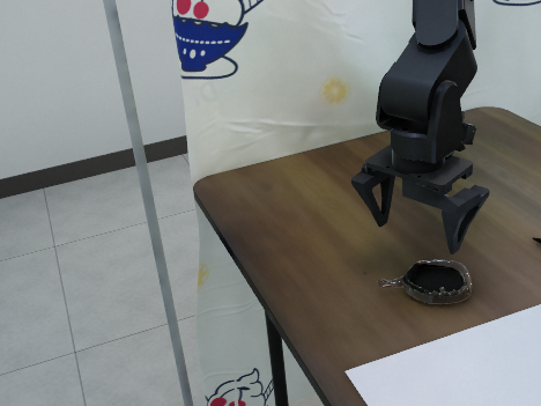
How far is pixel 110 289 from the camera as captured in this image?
214.0cm

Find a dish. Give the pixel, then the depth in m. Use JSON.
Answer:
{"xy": [447, 274], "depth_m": 0.828}

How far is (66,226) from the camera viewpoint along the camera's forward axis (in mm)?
2509

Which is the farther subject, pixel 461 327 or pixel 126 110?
pixel 126 110

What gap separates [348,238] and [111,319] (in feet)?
4.12

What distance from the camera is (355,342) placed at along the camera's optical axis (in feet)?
2.48

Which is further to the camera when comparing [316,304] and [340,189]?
[340,189]

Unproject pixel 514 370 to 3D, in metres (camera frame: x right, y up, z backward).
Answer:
(0.245, -0.168, -0.698)

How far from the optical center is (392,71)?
71.7cm

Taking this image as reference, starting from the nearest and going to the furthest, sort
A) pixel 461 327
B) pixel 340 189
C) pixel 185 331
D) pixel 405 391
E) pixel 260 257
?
pixel 405 391, pixel 461 327, pixel 260 257, pixel 340 189, pixel 185 331

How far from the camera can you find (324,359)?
0.74m

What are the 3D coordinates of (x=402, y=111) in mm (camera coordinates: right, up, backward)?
(138, 95, -714)

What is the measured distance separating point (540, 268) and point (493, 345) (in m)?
0.16

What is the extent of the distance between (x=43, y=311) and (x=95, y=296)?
0.16 metres

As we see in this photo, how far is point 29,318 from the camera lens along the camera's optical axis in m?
2.05

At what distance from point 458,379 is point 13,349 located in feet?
5.11

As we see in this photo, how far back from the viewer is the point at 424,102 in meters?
0.69

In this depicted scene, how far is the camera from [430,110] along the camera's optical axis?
694 mm
